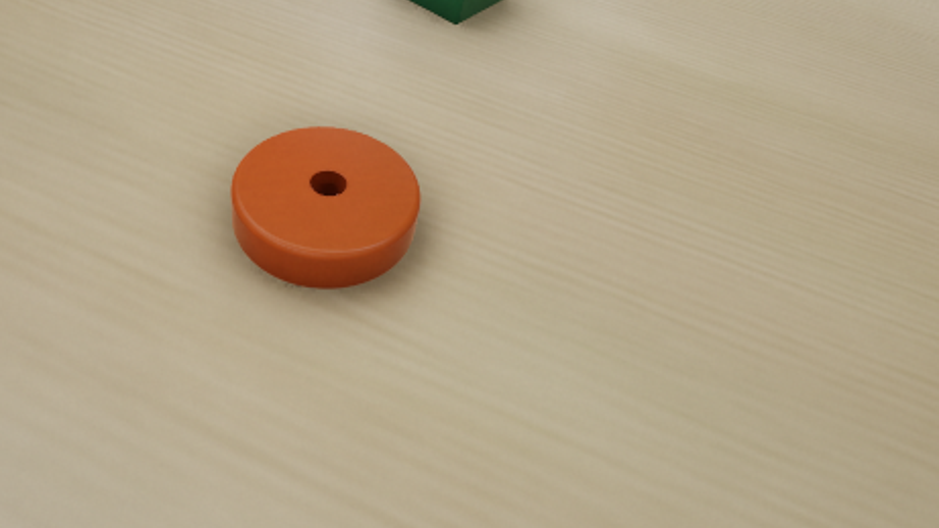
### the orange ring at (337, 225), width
That'd be about 3.5 cm.

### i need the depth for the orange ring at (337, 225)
That's 12.0 cm.

